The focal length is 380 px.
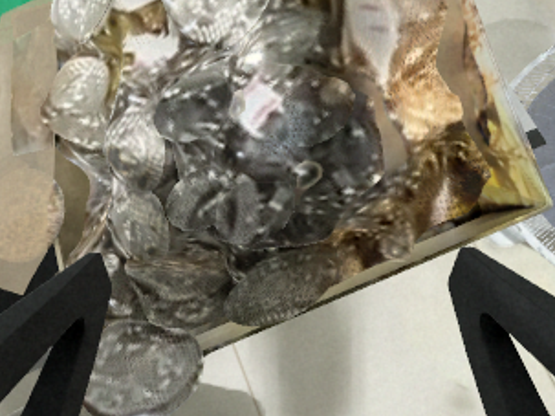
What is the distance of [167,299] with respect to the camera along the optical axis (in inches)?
6.27

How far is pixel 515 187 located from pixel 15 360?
20.9 centimetres

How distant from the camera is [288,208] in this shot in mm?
123

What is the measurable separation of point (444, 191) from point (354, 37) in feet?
0.27

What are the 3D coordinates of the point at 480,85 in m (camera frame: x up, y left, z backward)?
(0.066, -0.107, -0.196)

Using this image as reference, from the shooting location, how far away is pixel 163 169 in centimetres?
14.1

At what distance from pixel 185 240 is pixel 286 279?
0.04m

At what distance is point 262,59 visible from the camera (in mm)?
122

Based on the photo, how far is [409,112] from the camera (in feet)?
0.50

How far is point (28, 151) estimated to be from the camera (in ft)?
0.52

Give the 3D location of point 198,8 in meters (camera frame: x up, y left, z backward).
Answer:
(0.076, 0.029, -0.135)

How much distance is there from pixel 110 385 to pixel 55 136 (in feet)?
0.34

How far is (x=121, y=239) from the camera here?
153 mm

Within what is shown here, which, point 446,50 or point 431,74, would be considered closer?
point 431,74

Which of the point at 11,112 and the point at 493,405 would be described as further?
the point at 11,112

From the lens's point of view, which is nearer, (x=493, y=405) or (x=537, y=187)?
(x=493, y=405)

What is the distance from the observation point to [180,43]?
14.4 cm
